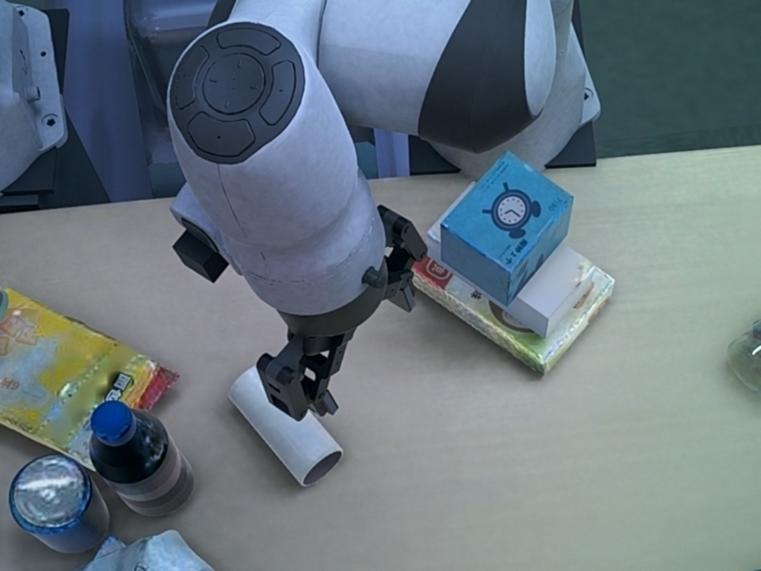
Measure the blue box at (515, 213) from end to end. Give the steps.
Real size ≈ 10.4 cm
Endpoints: (464, 276), (546, 177)
Size in pixels = sqrt((546 - 464)^2 + (276 - 177)^2) = 129 px
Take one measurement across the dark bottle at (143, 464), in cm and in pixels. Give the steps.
Real size ≈ 5.8 cm
Endpoints: (110, 486), (174, 444)
Size in pixels = sqrt((174 - 110)^2 + (486 - 444)^2) = 77 px
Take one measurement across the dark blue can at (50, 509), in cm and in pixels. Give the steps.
Real size ≈ 6.3 cm
Endpoints: (20, 526), (95, 485)
Size in pixels = sqrt((95 - 20)^2 + (526 - 485)^2) = 85 px
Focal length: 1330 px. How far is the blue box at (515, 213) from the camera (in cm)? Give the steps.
Distance = focal length * real size / size in pixels = 1330 * 10.4 / 129 = 107.2 cm
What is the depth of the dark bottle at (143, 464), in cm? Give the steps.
Distance = focal length * real size / size in pixels = 1330 * 5.8 / 77 = 100.2 cm
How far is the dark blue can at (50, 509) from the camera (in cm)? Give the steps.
Distance = focal length * real size / size in pixels = 1330 * 6.3 / 85 = 98.6 cm
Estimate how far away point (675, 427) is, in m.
1.107
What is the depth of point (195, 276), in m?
1.187
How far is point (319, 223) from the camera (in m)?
0.689
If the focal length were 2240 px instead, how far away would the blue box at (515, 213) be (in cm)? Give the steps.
Distance = focal length * real size / size in pixels = 2240 * 10.4 / 129 = 180.6 cm
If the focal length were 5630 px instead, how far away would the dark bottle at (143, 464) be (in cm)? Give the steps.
Distance = focal length * real size / size in pixels = 5630 * 5.8 / 77 = 424.1 cm
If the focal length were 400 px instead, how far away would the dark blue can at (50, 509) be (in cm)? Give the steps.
Distance = focal length * real size / size in pixels = 400 * 6.3 / 85 = 29.6 cm
